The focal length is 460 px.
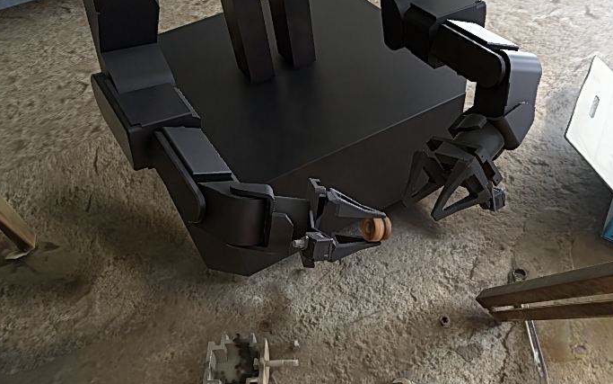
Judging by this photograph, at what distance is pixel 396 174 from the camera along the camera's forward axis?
875 millimetres

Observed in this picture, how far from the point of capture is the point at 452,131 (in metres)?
0.634

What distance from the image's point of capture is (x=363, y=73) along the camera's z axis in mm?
898

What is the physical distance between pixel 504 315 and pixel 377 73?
49.9cm

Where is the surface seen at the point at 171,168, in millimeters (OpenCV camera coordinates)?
(-176, -30, 603)

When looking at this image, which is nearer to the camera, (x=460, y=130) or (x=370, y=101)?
(x=460, y=130)

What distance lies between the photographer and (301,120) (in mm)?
819

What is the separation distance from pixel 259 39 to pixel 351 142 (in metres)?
0.276

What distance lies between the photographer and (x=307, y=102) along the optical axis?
0.855 m

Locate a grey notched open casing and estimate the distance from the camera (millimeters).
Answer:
(236, 361), 777 millimeters

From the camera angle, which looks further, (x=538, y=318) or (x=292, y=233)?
(x=538, y=318)

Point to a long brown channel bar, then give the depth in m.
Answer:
(519, 292), 0.648 m

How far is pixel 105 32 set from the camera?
64.8 cm

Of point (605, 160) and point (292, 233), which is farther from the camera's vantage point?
point (605, 160)

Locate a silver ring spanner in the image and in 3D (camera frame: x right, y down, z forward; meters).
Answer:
(529, 329), at (0.376, 0.231, 0.751)

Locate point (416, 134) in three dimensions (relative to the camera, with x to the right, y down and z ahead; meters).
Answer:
(0.202, -0.105, 0.829)

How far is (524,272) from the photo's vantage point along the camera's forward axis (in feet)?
2.688

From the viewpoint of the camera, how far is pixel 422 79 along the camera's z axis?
0.861m

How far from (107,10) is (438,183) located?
1.666ft

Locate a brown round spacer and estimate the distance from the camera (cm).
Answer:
[382, 232], 57.8 cm

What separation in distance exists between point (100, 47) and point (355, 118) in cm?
41.6
